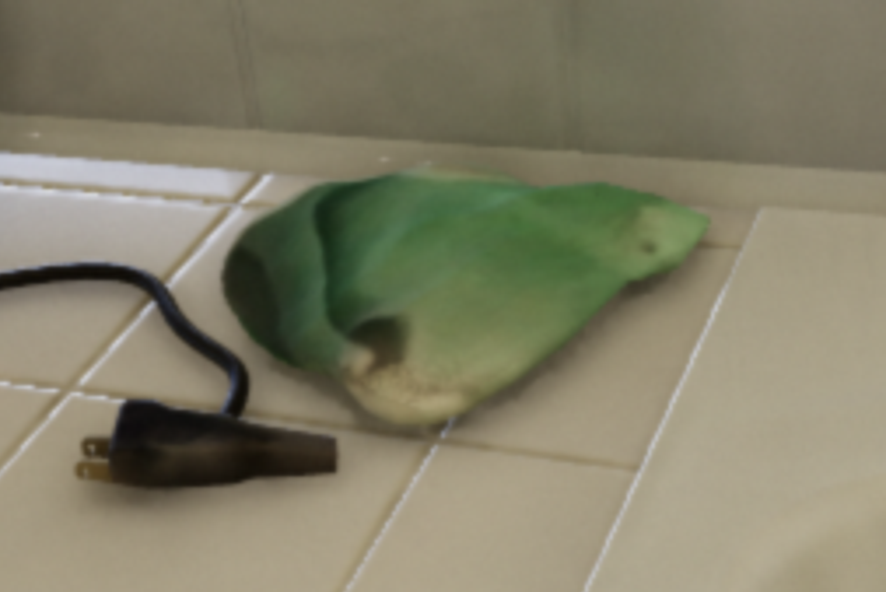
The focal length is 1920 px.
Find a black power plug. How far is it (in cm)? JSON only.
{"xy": [236, 450], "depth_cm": 48.8}
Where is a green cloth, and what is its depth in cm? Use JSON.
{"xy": [334, 292], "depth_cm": 53.6}
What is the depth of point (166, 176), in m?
0.658
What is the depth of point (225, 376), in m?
0.540
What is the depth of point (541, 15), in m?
0.585
